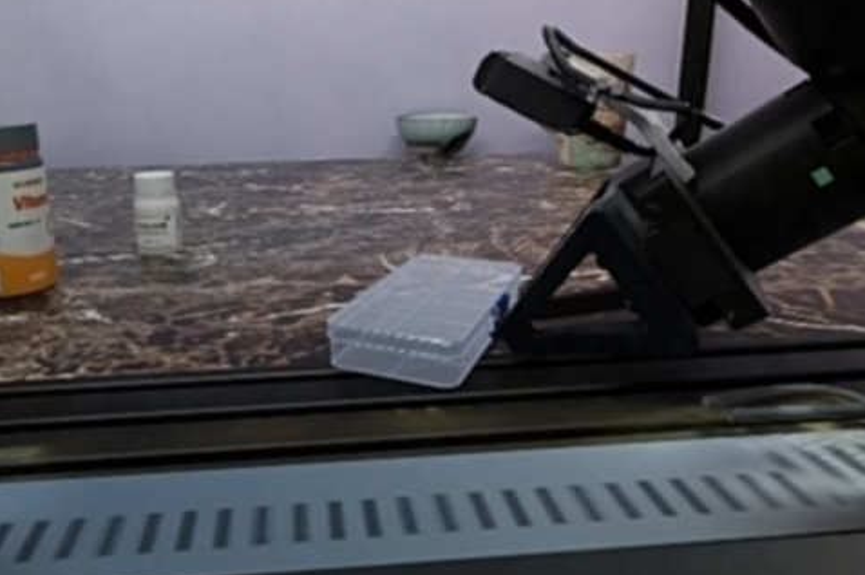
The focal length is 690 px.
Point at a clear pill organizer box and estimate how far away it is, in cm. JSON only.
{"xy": [420, 297], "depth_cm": 34.1}
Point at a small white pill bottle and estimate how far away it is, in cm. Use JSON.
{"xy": [151, 237], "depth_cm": 50.6}
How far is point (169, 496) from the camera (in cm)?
21.9
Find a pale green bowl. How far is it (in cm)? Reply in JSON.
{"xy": [451, 127], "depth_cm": 92.5}
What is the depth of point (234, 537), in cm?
19.9
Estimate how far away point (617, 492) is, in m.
0.216
